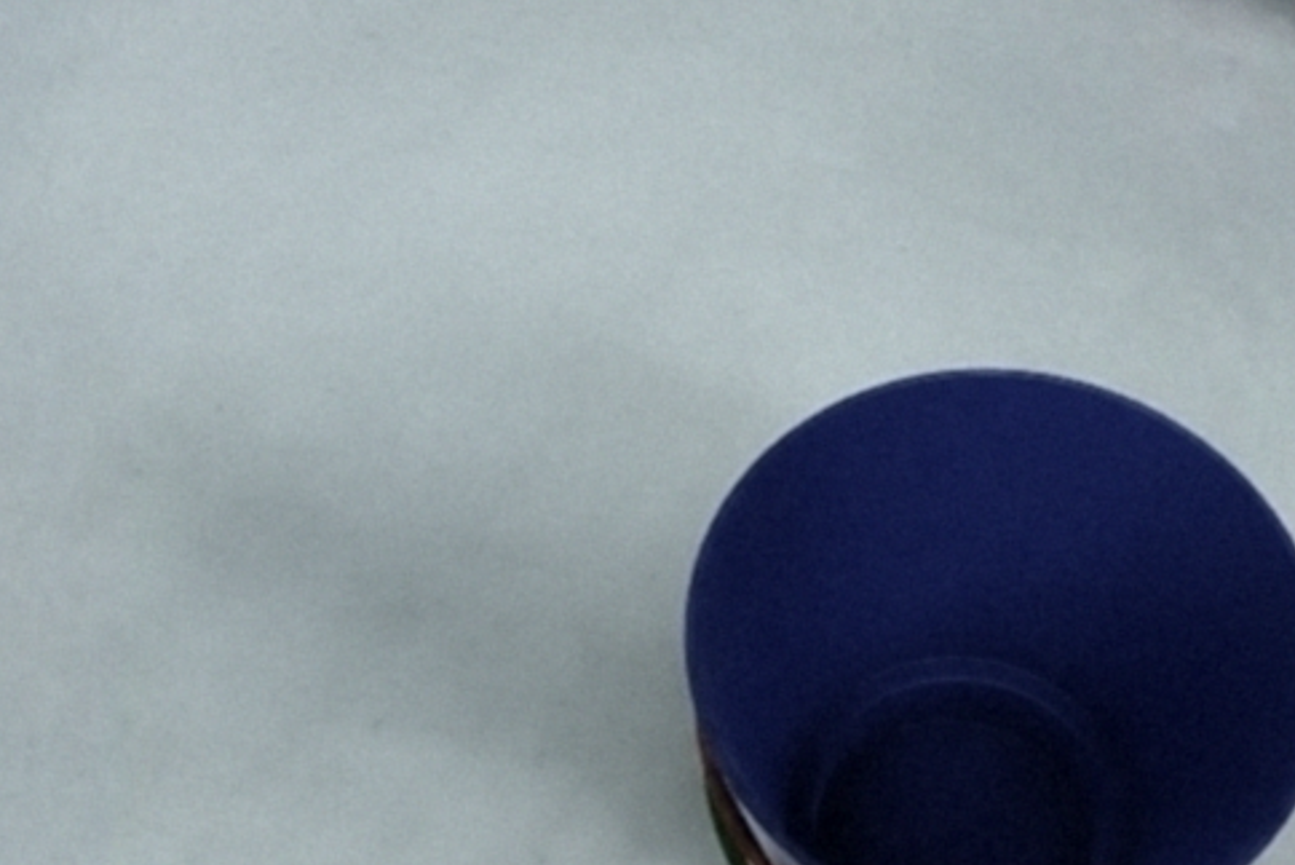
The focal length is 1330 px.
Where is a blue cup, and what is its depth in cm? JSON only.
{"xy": [940, 619], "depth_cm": 21.0}
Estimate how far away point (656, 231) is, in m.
0.345
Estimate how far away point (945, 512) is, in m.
0.191
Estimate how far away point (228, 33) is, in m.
0.419
